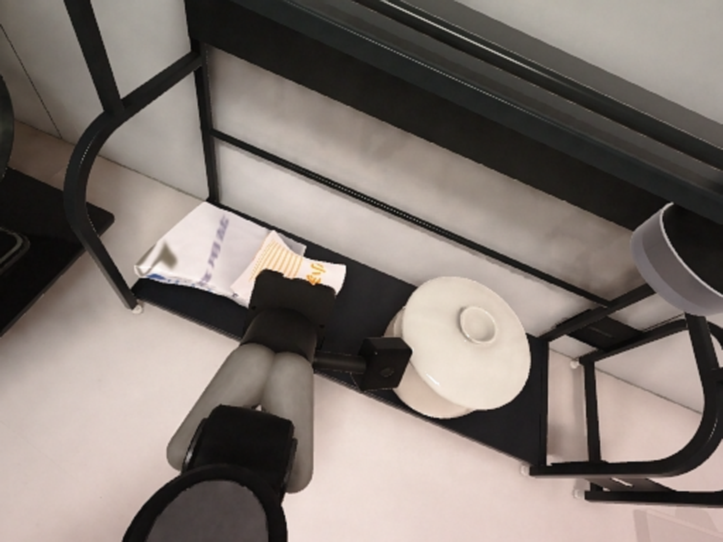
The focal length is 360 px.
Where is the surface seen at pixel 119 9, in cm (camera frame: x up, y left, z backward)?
(23.7, 21.9, -32.5)

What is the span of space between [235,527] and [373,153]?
314 mm

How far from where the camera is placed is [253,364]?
9.17 inches

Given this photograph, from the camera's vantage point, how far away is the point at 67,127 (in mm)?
483

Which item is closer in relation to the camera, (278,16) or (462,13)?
(278,16)

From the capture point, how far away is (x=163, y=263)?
0.37 m

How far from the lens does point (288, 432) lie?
0.21 m

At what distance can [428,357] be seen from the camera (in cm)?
33.0

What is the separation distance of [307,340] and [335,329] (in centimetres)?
15.6

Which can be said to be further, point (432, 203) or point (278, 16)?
point (432, 203)

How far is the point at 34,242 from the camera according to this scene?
418 millimetres

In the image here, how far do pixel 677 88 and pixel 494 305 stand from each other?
22.1 cm

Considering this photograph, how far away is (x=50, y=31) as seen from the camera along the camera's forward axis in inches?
14.53

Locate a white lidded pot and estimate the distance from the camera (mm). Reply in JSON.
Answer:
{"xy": [494, 369], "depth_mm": 337}

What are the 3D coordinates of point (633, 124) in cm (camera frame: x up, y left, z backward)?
(6.4, -11.9, -15.7)

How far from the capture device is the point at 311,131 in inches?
14.31

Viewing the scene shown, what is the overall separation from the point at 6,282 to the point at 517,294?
58.6cm

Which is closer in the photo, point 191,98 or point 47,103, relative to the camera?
point 191,98

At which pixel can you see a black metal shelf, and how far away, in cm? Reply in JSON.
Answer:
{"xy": [479, 62], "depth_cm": 18.6}
